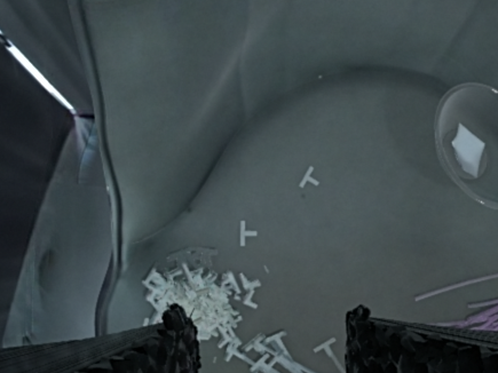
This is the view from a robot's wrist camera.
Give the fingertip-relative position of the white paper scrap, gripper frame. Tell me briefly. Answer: Head 19.2 centimeters to the right, 1.9 centimeters up and 26.2 centimeters forward.
